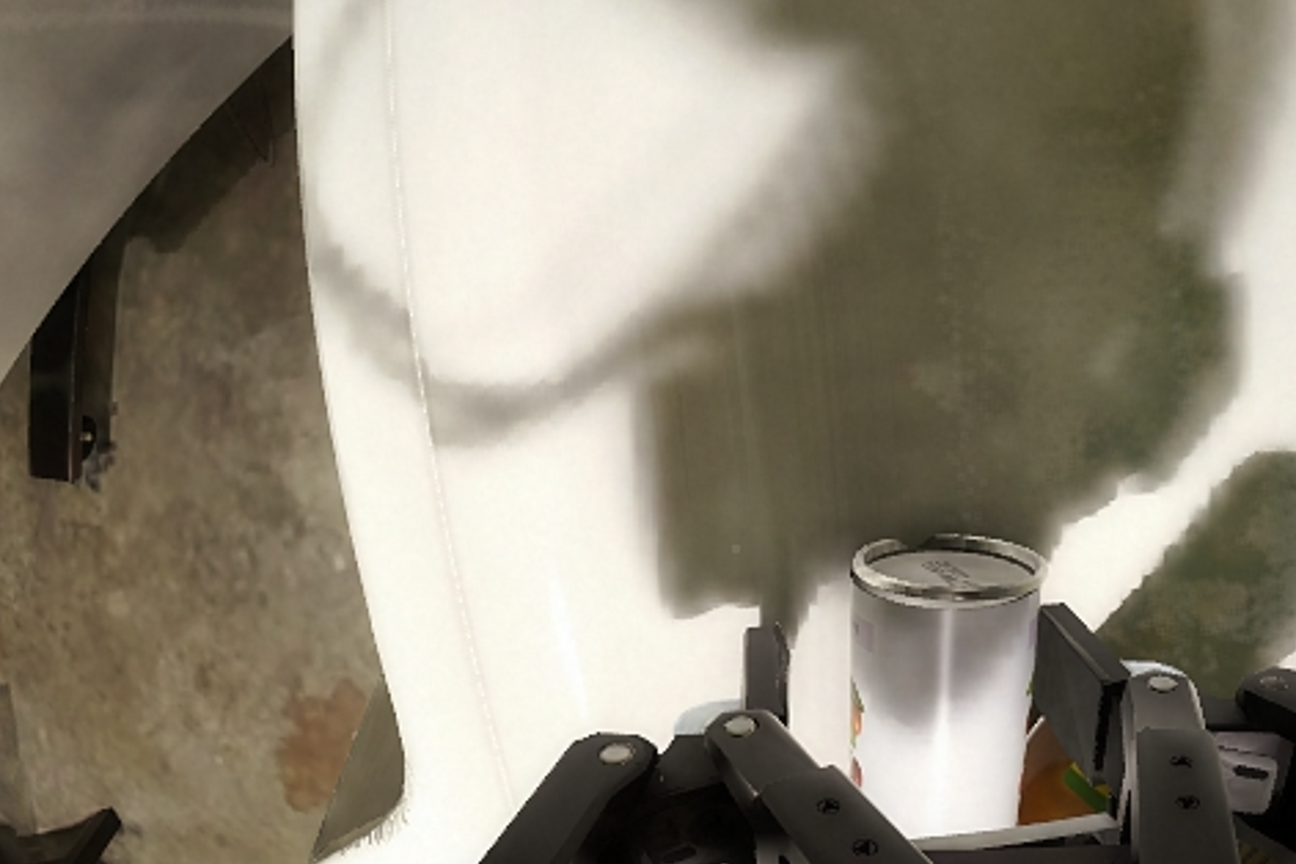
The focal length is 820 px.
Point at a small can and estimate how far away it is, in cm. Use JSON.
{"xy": [980, 617], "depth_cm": 15.0}
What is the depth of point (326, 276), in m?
0.175
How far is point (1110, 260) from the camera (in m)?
0.183
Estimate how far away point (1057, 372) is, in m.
0.186
